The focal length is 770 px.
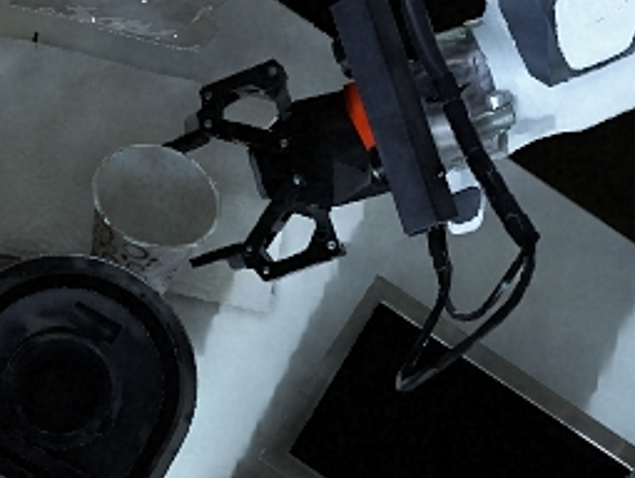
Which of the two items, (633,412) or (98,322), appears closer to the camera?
(98,322)

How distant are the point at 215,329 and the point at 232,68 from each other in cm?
22.7

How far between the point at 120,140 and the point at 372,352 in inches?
18.08

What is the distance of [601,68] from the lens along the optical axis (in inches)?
18.84

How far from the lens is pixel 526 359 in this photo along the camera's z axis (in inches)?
27.21

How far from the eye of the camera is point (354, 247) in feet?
2.22

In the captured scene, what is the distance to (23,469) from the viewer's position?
0.32 m

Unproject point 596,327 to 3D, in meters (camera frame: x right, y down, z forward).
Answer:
(0.236, 0.079, 0.711)

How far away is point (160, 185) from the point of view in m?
0.57

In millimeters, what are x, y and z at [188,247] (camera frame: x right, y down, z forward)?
(-85, 6, 503)

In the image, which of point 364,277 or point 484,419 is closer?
point 364,277

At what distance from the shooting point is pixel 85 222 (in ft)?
2.03

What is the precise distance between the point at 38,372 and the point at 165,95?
353mm

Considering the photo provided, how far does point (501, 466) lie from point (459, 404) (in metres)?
0.09

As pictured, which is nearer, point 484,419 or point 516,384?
point 516,384

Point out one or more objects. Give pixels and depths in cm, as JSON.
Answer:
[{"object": "clear plastic bag", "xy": [165, 8], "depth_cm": 58.2}, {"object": "white patterned paper cup", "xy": [163, 230], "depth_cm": 59.4}]

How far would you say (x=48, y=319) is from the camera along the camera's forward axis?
1.106 ft

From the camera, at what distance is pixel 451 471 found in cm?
96.5
